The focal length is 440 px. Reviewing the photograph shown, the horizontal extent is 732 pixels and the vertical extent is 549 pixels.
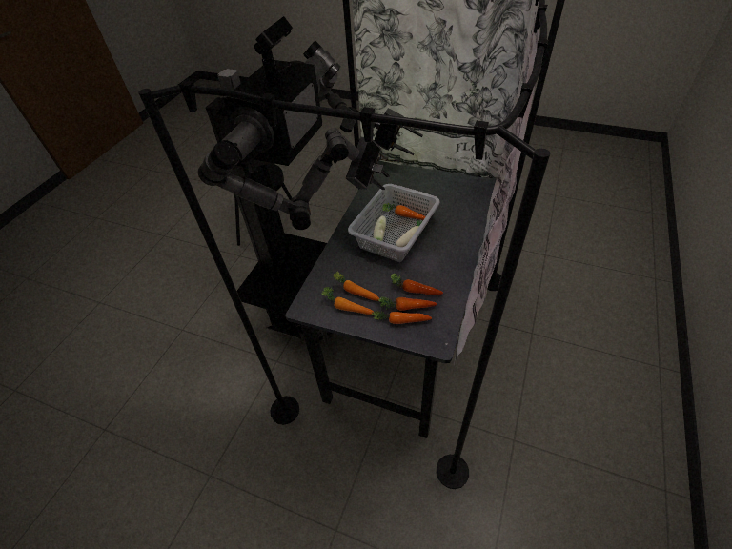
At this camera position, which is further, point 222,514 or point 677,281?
point 677,281

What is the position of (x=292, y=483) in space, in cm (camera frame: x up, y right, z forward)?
(-89.3, -31.5, 188.6)

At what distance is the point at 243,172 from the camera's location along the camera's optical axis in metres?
1.756

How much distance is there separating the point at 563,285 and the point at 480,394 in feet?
2.863

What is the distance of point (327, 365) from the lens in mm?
2257

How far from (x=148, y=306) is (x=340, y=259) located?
58.06 inches

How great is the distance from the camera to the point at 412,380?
2.175 meters

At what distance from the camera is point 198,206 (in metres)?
1.166

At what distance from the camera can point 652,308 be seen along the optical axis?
2.382 metres

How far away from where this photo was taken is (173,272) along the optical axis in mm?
2755

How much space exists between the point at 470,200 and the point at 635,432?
125.7cm

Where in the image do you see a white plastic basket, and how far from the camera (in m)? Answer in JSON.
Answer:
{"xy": [358, 230], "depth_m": 1.734}

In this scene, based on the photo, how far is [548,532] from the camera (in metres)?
1.717

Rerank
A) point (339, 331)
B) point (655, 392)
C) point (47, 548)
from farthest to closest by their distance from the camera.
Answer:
1. point (655, 392)
2. point (47, 548)
3. point (339, 331)

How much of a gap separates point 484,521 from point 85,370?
6.819ft

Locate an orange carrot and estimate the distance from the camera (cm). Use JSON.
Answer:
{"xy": [418, 287], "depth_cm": 156.6}

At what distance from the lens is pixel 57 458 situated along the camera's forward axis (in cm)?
201.2

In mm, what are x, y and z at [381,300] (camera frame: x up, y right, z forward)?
(-91, 55, 1531)

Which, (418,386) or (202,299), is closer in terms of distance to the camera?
(418,386)
